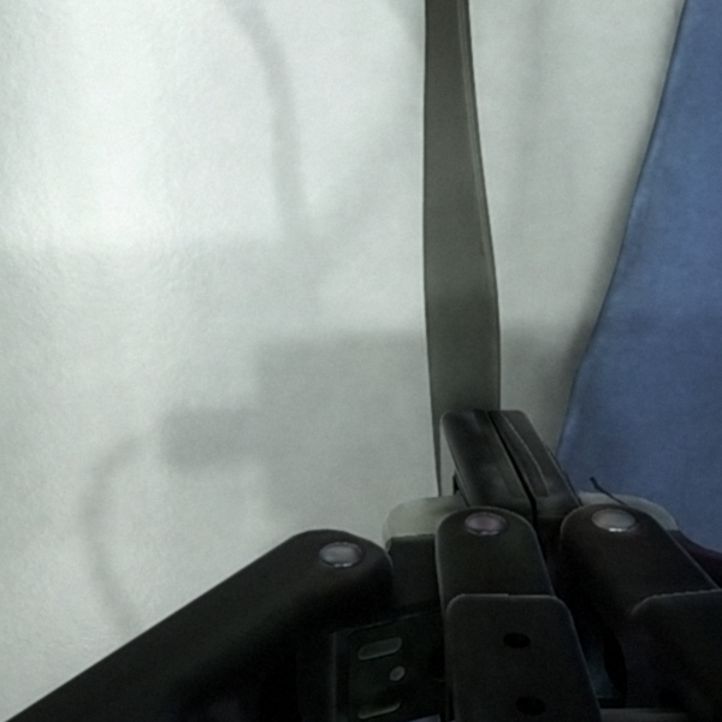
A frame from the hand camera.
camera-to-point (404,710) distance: 12.4 cm
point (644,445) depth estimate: 23.6 cm
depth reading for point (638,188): 21.6 cm
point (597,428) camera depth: 23.4 cm
